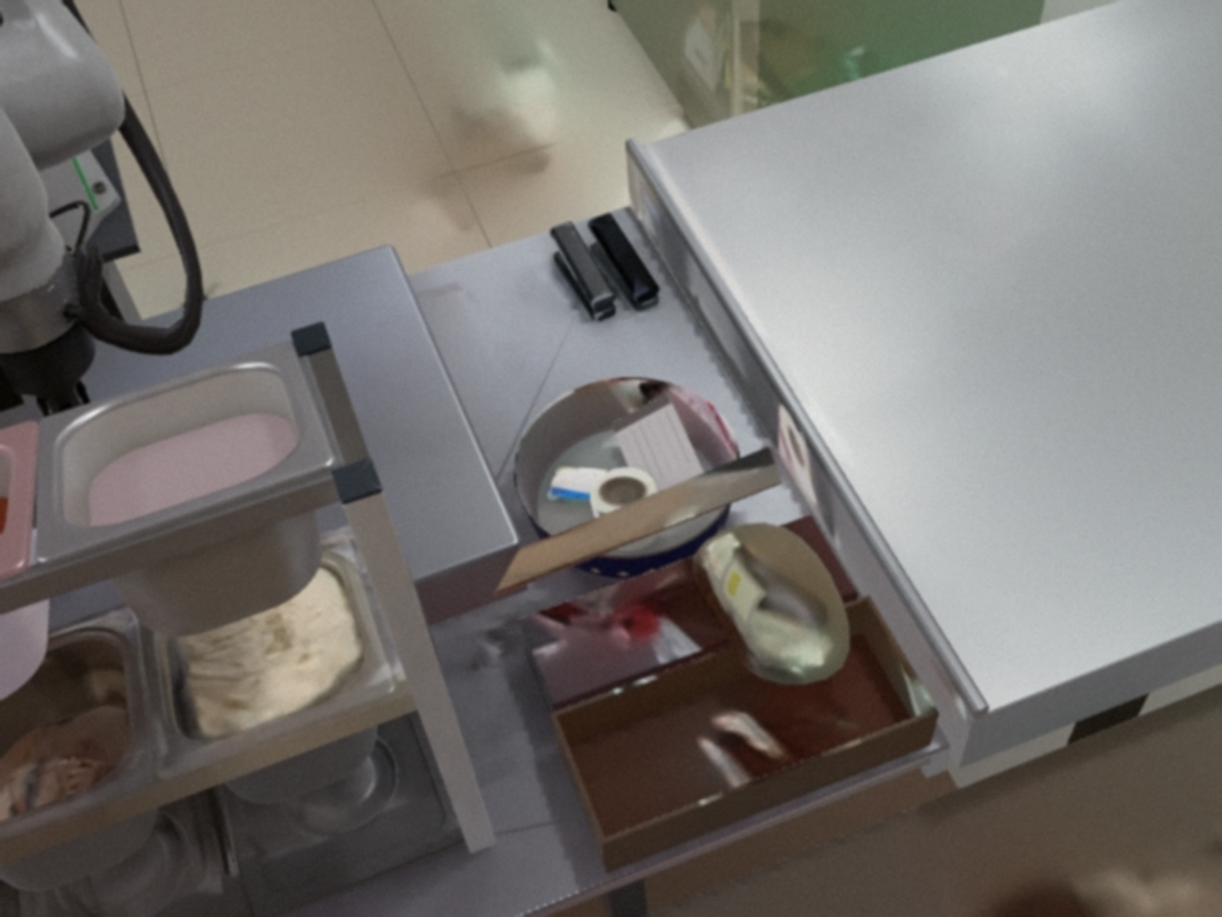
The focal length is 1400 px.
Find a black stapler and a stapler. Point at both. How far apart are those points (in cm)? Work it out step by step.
Black stapler: at (613, 247), depth ≈ 143.3 cm
Stapler: at (568, 255), depth ≈ 142.6 cm
Difference across the image ≈ 4.6 cm
Depth difference = 143.3 - 142.6 = 0.7 cm
Total distance = sqrt(difference across the image^2 + depth difference^2) = sqrt(4.6^2 + 0.7^2) = 4.7 cm
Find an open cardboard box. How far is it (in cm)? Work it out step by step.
Location: (642, 758)
Opposite edges: (556, 744), (882, 616)
Size in the image = sqrt((882 - 556)^2 + (744 - 616)^2) = 350 px
Actual size ≈ 28.4 cm
Distance from the camera = focal length * actual size / size in the image = 1400 * 28.4 / 350 = 113.6 cm
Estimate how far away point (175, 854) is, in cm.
109.6
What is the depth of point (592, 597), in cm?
115.1
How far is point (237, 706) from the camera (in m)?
0.94
